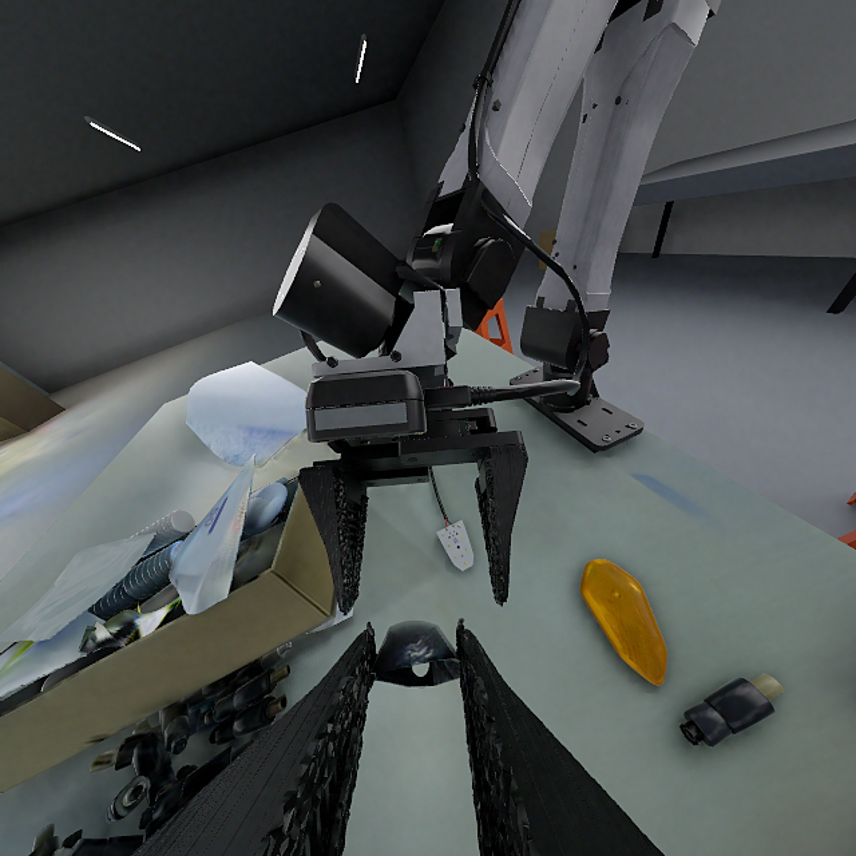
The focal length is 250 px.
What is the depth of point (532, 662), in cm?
20.1
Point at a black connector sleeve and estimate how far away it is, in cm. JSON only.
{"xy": [705, 718], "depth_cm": 15.3}
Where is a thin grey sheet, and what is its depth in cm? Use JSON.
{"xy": [99, 579], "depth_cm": 24.3}
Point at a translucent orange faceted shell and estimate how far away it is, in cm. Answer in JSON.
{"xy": [622, 617], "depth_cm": 19.6}
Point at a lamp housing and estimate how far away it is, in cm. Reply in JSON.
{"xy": [416, 642], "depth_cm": 8.6}
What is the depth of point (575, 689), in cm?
18.5
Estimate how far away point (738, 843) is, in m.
0.13
